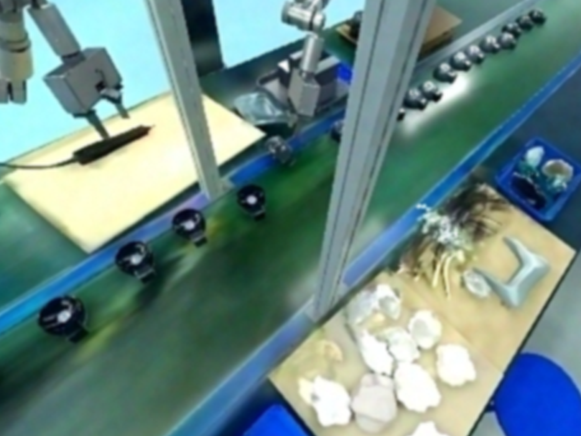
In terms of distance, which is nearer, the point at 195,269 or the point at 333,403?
the point at 333,403

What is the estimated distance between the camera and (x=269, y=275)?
37.30 inches

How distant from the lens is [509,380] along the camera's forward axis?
110.3 cm

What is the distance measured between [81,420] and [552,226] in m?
1.27

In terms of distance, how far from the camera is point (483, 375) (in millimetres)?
797

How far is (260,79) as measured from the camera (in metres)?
1.29

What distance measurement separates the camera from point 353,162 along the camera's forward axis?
0.40 metres

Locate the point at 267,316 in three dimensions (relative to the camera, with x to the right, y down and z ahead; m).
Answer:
(-0.039, 0.228, 0.896)

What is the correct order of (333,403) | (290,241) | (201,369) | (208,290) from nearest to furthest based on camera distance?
(333,403)
(201,369)
(208,290)
(290,241)

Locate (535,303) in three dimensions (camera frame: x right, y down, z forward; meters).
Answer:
(0.668, 0.233, 0.878)

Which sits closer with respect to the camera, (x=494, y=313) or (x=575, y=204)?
(x=494, y=313)

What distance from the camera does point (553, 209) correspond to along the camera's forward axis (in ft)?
3.25

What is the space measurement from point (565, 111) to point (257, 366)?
1.49 m

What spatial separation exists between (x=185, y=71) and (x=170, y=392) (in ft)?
2.10

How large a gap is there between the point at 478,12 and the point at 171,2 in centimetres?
171.8

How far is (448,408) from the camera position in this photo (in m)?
0.77

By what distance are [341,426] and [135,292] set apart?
1.810ft

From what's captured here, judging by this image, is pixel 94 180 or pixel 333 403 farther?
pixel 94 180

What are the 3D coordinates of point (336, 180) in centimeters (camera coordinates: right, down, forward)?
(6.4, -5.0, 45.1)

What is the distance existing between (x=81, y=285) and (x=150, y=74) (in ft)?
6.40

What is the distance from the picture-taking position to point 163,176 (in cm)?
106.6

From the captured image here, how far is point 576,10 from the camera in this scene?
170.4cm

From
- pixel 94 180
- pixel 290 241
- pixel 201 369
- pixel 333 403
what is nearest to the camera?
pixel 333 403
